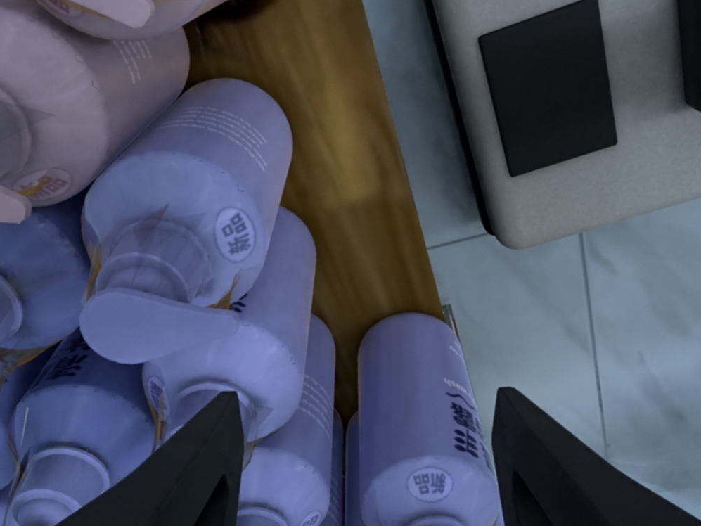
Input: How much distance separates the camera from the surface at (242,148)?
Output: 284 mm
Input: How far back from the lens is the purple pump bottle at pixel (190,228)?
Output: 231 mm
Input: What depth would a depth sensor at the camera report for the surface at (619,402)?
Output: 1316 mm
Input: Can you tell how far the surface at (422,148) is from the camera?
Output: 1041 mm
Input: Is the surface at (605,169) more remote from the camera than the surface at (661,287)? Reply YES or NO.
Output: NO
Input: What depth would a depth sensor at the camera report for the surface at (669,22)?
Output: 759 mm
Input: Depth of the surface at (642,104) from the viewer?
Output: 808 mm
